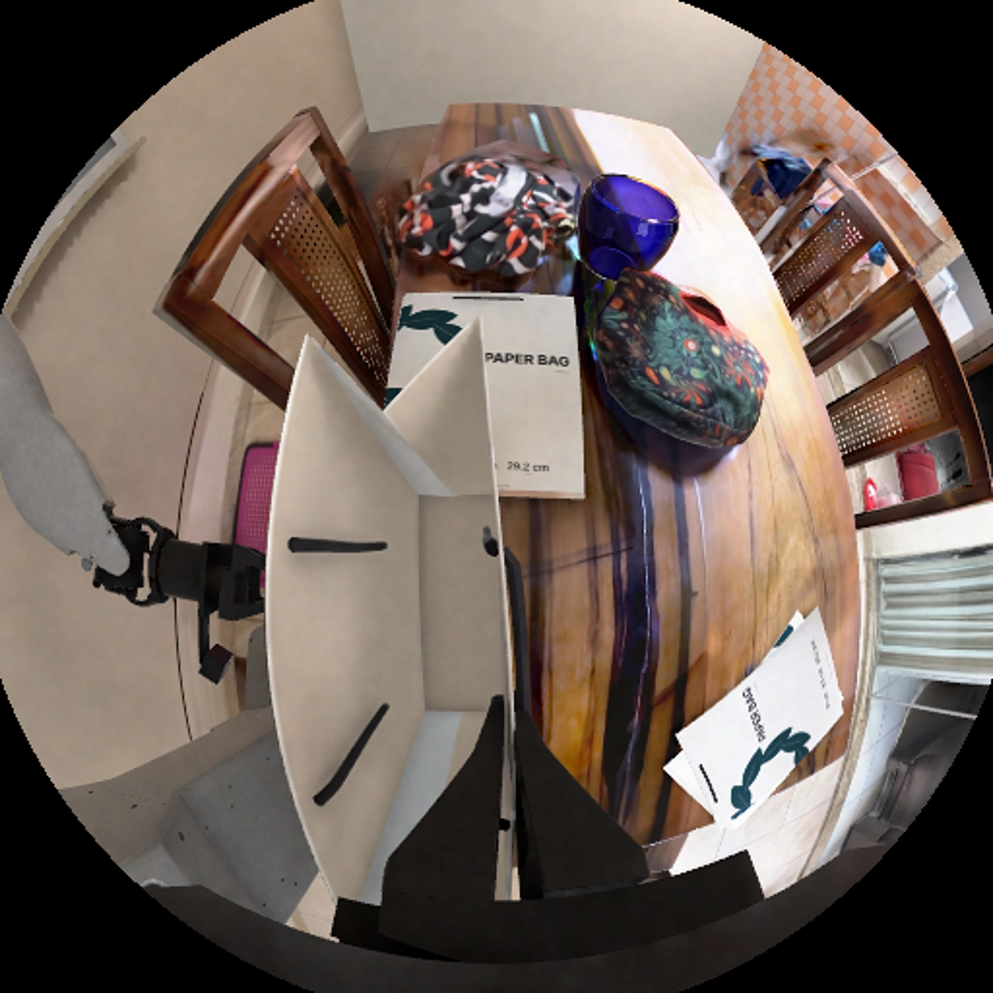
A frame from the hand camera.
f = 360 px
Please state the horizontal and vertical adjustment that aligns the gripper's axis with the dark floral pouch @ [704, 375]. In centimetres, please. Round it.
26 centimetres to the right, then 12 centimetres up
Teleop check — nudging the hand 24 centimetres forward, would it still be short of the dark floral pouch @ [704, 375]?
yes
